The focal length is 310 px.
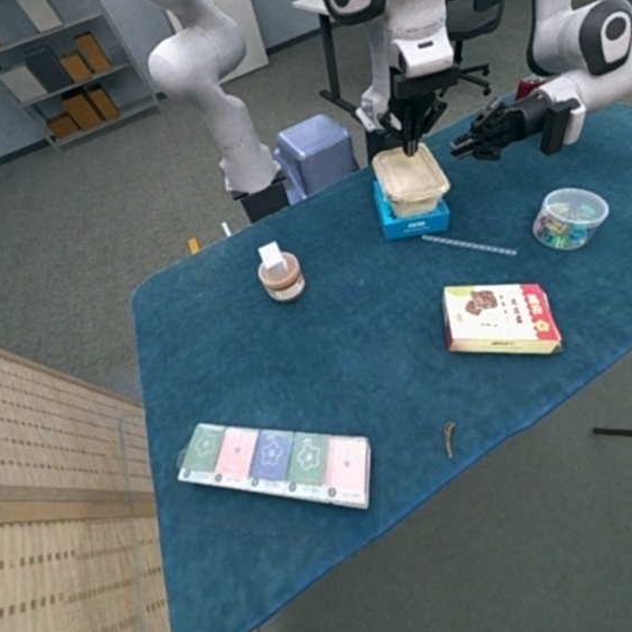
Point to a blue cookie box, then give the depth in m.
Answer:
(440, 217), 0.618 m

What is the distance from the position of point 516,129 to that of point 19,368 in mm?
1366

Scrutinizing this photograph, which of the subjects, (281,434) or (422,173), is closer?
(281,434)

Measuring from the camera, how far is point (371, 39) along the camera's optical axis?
2.292 feet

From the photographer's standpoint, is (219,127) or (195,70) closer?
(195,70)

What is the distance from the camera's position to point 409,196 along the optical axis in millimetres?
565

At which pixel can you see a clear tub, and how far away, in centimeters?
(559, 241), 55.0 centimeters

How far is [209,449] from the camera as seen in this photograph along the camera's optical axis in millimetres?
493

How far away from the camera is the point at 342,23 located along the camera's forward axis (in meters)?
0.402

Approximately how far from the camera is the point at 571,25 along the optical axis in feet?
1.465

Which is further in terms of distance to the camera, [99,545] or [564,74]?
[99,545]

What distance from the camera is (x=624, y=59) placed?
443 millimetres

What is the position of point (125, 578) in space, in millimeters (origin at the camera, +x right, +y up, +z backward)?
(-383, -519, -727)

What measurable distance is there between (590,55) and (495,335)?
0.512 metres

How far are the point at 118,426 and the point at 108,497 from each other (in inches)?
13.91

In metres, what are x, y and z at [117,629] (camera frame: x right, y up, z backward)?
(-0.350, -0.545, -0.651)

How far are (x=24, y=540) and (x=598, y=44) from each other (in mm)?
1270

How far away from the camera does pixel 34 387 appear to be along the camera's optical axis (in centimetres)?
89.4

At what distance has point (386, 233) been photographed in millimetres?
654
